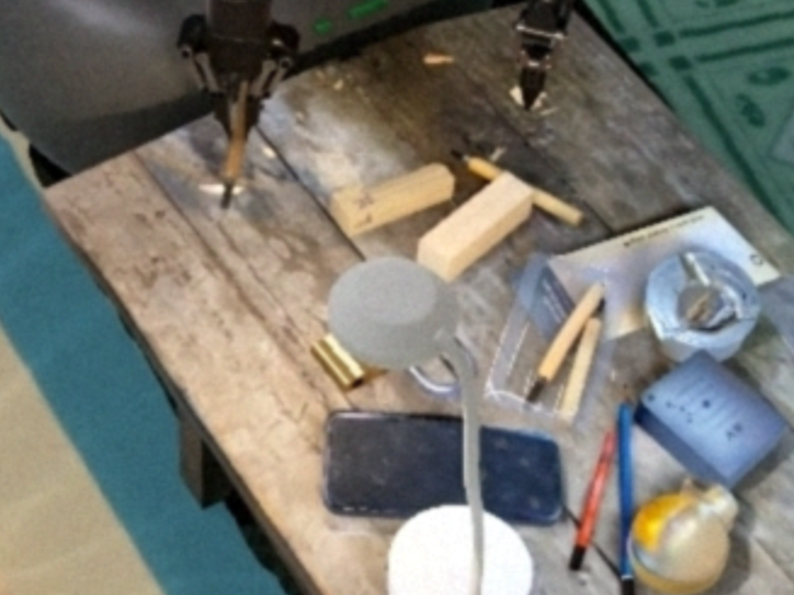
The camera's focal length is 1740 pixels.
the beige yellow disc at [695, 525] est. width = 0.07 metres.
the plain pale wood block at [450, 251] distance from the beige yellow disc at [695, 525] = 0.30 metres.
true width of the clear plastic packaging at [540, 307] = 0.08 metres.
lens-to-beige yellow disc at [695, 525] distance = 1.24 metres.
